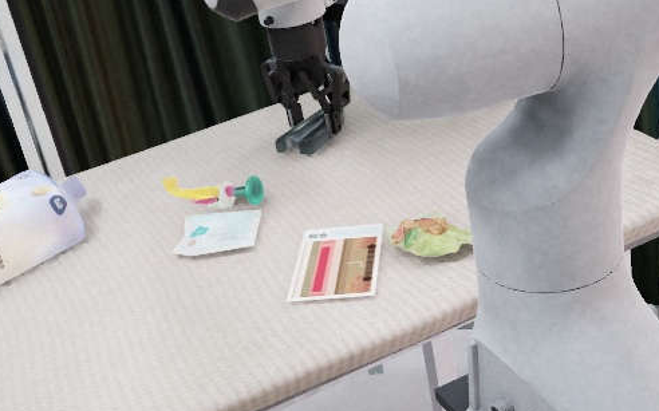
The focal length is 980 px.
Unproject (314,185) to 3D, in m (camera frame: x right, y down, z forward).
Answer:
(-0.020, -0.025, 1.239)

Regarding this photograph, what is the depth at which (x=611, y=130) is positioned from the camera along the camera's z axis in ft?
2.18

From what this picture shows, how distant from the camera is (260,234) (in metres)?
1.15

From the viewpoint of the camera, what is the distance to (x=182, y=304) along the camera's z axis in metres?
1.05

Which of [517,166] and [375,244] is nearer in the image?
[517,166]

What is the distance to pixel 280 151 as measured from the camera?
4.371 ft

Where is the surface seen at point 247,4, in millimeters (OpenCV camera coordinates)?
(-94, -229, 1110)

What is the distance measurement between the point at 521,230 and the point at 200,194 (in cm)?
64.0

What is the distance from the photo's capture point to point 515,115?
735 millimetres

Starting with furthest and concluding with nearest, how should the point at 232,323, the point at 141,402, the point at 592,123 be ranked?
the point at 232,323 → the point at 141,402 → the point at 592,123

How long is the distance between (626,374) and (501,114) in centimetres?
65.4

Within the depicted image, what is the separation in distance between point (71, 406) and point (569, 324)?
18.95 inches

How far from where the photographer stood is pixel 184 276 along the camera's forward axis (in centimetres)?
110.3

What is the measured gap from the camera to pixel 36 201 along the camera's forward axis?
1171 mm

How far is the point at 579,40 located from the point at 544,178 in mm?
101

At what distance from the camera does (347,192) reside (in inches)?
47.55

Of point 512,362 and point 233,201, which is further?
point 233,201
